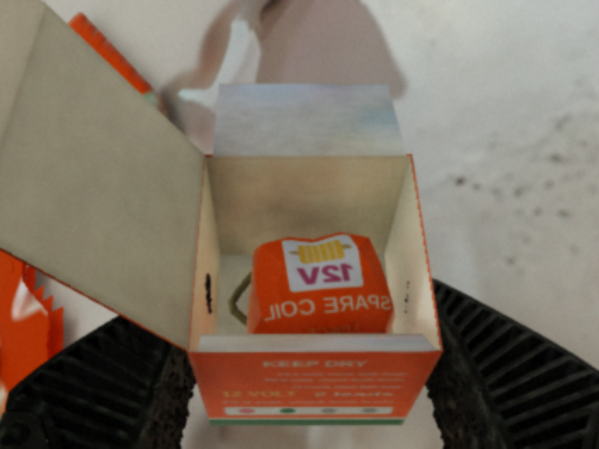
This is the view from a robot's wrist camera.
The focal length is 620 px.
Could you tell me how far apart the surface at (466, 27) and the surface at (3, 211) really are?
199 millimeters
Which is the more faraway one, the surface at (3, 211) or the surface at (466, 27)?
the surface at (466, 27)
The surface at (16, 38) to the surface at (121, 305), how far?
46 millimeters
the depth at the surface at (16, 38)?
96 millimeters
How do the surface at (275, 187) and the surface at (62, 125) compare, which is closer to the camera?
the surface at (62, 125)
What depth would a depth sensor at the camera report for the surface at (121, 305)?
102 millimeters
